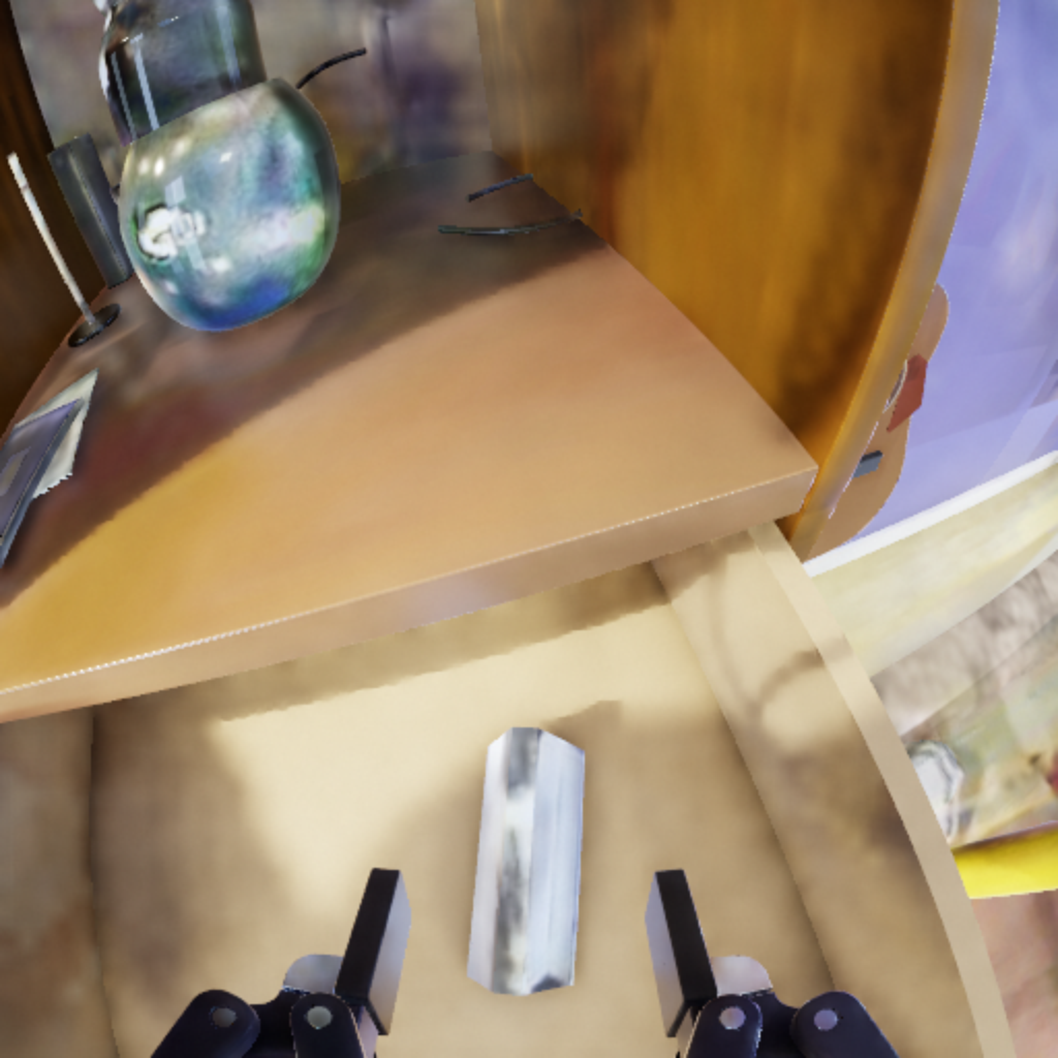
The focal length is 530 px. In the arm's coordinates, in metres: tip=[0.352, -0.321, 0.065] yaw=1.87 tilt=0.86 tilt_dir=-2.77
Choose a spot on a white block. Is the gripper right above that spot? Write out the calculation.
White block: pixel (536, 945)
Spot straight below the gripper: (539, 881)
Offset right in the image ≈ -0.001 m
Offset up in the image ≈ -0.022 m
Image right, in the arm's axes = (cos(yaw), sin(yaw)) = (cos(1.87), sin(1.87)) = (-0.295, 0.956)
Image up, in the arm's axes = (-sin(yaw), cos(yaw)) = (-0.956, -0.295)
Move = offset right × image right + offset up × image up = -0.001 × (-0.295, 0.956) + (-0.022) × (-0.956, -0.295) = (0.021, 0.006) m
New position = tip + move = (0.352, -0.321) + (0.021, 0.006) = (0.373, -0.315) m
Distance to move = √(0.021² + 0.006²) = 0.022 m
Lined up (within 0.02 m)? 0.022 ≥ 0.02, so no
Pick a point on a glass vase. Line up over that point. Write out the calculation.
Glass vase: pixel (201, 215)
Spot straight below the gripper: (539, 881)
Offset right in the image ≈ -0.103 m
Offset up in the image ≈ 0.171 m
Image right, in the arm's axes = (cos(yaw), sin(yaw)) = (cos(1.87), sin(1.87)) = (-0.295, 0.956)
Image up, in the arm's axes = (-sin(yaw), cos(yaw)) = (-0.956, -0.295)
Move = offset right × image right + offset up × image up = -0.103 × (-0.295, 0.956) + 0.171 × (-0.956, -0.295) = (-0.133, -0.149) m
New position = tip + move = (0.352, -0.321) + (-0.133, -0.149) = (0.219, -0.470) m
Distance to move = √((-0.133)² + (-0.149)²) = 0.200 m
Already lined up (within 0.02 m)? 0.200 ≥ 0.02, so no
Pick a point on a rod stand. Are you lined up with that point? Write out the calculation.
Rod stand: pixel (89, 325)
Spot straight below the gripper: (539, 881)
Offset right in the image ≈ -0.275 m
Offset up in the image ≈ 0.249 m
Image right, in the arm's axes = (cos(yaw), sin(yaw)) = (cos(1.87), sin(1.87)) = (-0.295, 0.956)
Image up, in the arm's axes = (-sin(yaw), cos(yaw)) = (-0.956, -0.295)
Move = offset right × image right + offset up × image up = -0.275 × (-0.295, 0.956) + 0.249 × (-0.956, -0.295) = (-0.157, -0.336) m
New position = tip + move = (0.352, -0.321) + (-0.157, -0.336) = (0.195, -0.657) m
Distance to move = √((-0.157)² + (-0.336)²) = 0.371 m
Lined up (within 0.02 m)? 0.371 ≥ 0.02, so no
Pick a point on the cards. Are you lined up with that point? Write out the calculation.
Cards: pixel (36, 447)
Spot straight below the gripper: (539, 881)
Offset right in the image ≈ -0.209 m
Offset up in the image ≈ 0.126 m
Image right, in the arm's axes = (cos(yaw), sin(yaw)) = (cos(1.87), sin(1.87)) = (-0.295, 0.956)
Image up, in the arm's axes = (-sin(yaw), cos(yaw)) = (-0.956, -0.295)
Move = offset right × image right + offset up × image up = -0.209 × (-0.295, 0.956) + 0.126 × (-0.956, -0.295) = (-0.059, -0.237) m
New position = tip + move = (0.352, -0.321) + (-0.059, -0.237) = (0.293, -0.558) m
Distance to move = √((-0.059)² + (-0.237)²) = 0.244 m
Lined up (within 0.02 m)? 0.244 ≥ 0.02, so no
